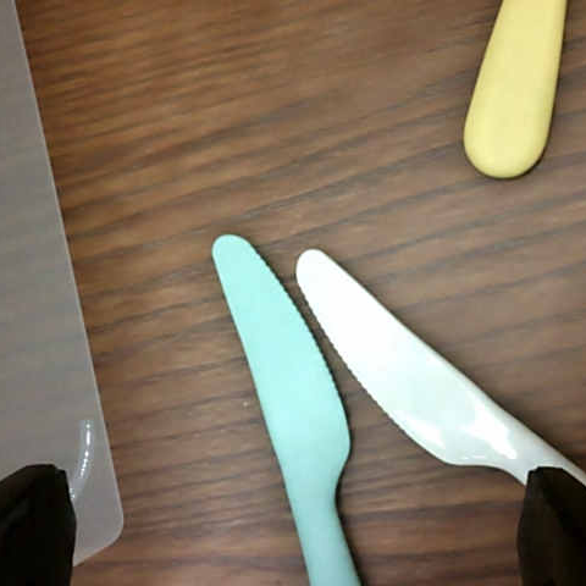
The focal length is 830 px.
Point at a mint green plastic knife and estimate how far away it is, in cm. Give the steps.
Location: (313, 434)
Endpoints: (264, 418), (338, 396)
Size in pixels = √((338 − 264)² + (418 − 396)²) = 77 px
True size ≈ 2.2 cm
Distance from the camera = focal length × true size / size in pixels = 830 × 2.2 / 77 = 23.7 cm
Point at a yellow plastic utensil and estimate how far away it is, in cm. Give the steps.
Location: (518, 109)
Endpoints: (477, 79), (555, 92)
Size in pixels = √((555 − 477)² + (92 − 79)²) = 79 px
True size ≈ 2.1 cm
Distance from the camera = focal length × true size / size in pixels = 830 × 2.1 / 79 = 22.1 cm
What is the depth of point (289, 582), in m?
0.232
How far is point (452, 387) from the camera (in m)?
0.222
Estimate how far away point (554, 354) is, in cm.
22.3
